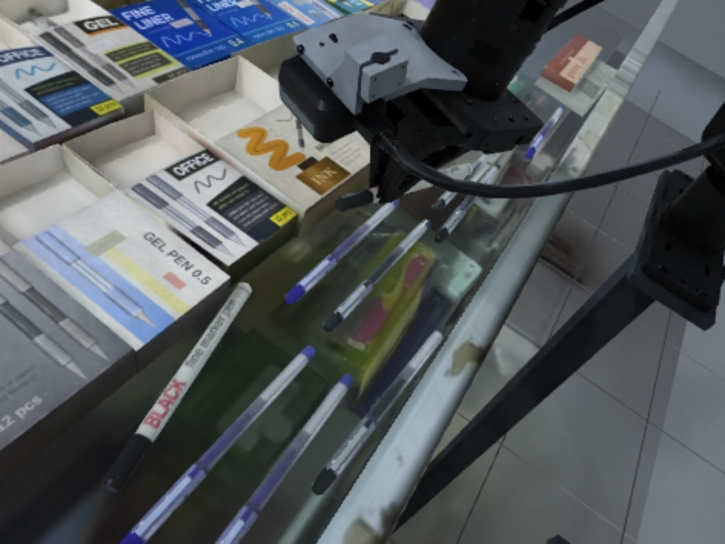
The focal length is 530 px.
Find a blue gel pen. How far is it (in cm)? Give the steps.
Position in the image: (255, 498)
Endpoints: (254, 505), (351, 376)
Size in the image = √((351 − 254)² + (505 − 376)²) = 161 px
Physical size ≈ 8.7 cm
Depth = focal length × physical size / size in the image = 530 × 8.7 / 161 = 28.6 cm
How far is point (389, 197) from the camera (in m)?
0.34
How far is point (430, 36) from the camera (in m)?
0.27
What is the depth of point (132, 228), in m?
0.32
